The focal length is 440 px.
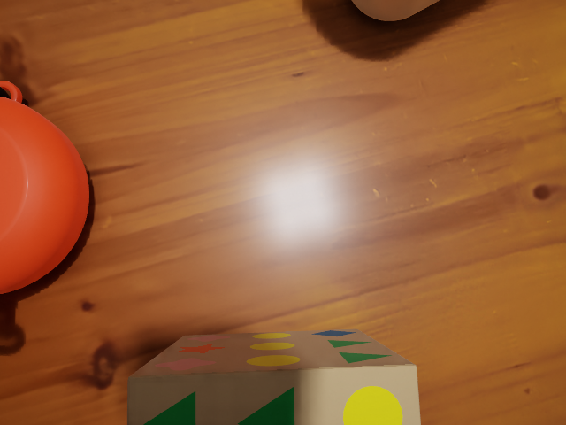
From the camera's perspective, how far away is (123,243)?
195 millimetres

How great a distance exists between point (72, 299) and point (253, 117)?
115 millimetres

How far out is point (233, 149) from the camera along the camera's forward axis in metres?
0.204

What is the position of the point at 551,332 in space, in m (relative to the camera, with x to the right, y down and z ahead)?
(0.124, 0.056, 0.202)

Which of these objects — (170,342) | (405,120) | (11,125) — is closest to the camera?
(11,125)

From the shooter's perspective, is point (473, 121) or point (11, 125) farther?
point (473, 121)

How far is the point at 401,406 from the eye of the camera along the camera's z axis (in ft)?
0.270

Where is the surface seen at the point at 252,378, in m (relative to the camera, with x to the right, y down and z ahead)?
(-0.006, 0.031, 0.082)

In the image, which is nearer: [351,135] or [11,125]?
[11,125]

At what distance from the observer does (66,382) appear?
0.608ft

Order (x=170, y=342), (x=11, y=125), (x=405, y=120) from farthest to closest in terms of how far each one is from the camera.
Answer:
(x=405, y=120) → (x=170, y=342) → (x=11, y=125)

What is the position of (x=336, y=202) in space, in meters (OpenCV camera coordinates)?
(0.025, -0.005, 0.204)

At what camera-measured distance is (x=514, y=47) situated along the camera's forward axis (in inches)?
8.67

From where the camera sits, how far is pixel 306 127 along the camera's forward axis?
0.207 metres

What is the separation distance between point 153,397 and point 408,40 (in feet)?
0.658

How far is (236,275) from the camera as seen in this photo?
0.643 ft

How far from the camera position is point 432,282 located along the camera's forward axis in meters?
0.202

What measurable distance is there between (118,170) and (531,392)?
213mm

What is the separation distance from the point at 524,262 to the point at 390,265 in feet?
0.212

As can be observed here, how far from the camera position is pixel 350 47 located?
214 mm

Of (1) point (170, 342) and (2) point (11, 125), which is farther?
(1) point (170, 342)

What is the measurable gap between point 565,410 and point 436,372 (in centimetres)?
6.2

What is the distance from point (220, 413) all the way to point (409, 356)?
5.39 inches
